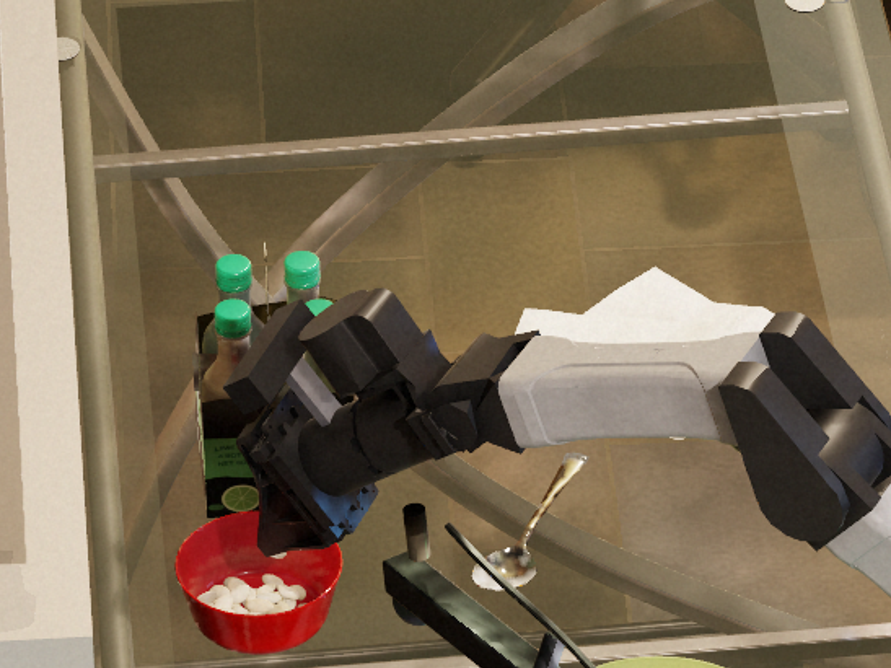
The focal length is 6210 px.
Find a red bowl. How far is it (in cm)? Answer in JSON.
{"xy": [194, 558], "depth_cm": 441.1}
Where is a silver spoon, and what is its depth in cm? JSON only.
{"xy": [522, 561], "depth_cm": 444.6}
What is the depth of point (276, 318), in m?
4.26
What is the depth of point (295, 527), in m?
4.33
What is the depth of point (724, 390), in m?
4.02
